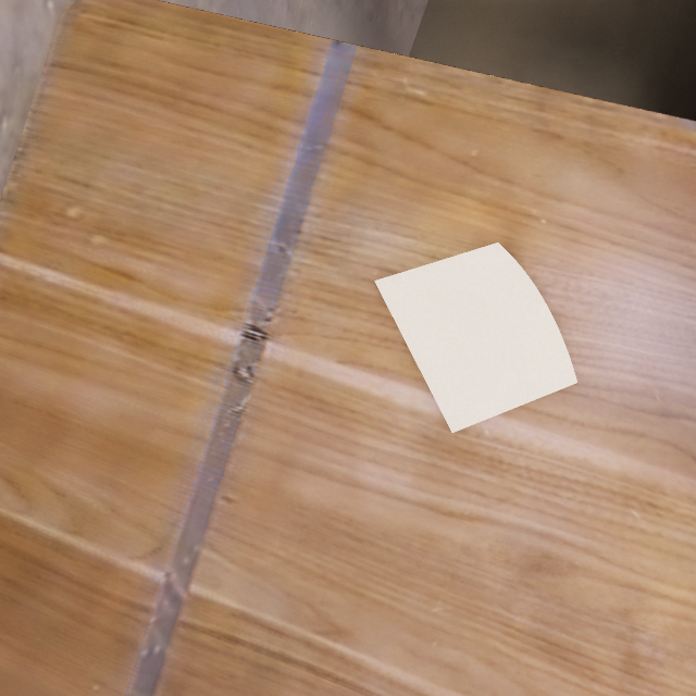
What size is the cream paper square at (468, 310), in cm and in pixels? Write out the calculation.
Real size ≈ 10.7 cm
Edge pixels: (447, 257), (509, 409)
Size in the image = √((509 - 447)² + (409 - 257)²) = 164 px
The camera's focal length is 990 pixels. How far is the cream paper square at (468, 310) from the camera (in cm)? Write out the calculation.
Depth = focal length × real size / size in the image = 990 × 10.7 / 164 = 64.6 cm
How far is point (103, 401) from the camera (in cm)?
70.9
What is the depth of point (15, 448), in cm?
72.4
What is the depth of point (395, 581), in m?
0.642
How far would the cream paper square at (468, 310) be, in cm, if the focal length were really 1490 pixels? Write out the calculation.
Depth = focal length × real size / size in the image = 1490 × 10.7 / 164 = 97.2 cm
